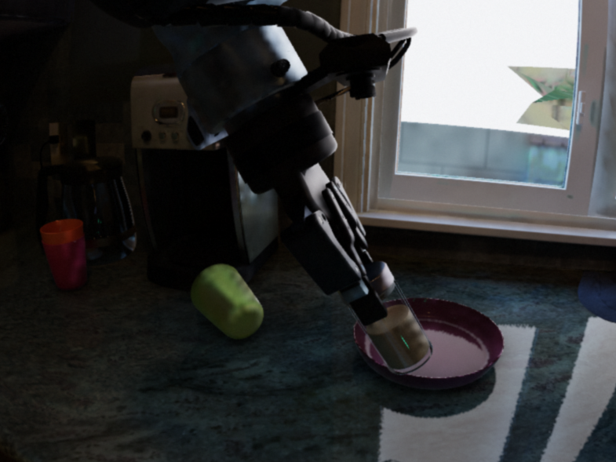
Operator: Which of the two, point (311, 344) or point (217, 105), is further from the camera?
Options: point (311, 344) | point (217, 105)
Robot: point (311, 344)
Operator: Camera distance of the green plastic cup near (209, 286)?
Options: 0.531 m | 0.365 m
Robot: 0.531 m
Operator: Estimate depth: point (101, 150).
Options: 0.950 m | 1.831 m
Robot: 0.950 m
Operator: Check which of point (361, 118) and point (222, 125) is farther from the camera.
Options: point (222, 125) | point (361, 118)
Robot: point (361, 118)
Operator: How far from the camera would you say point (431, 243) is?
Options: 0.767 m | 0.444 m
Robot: 0.767 m
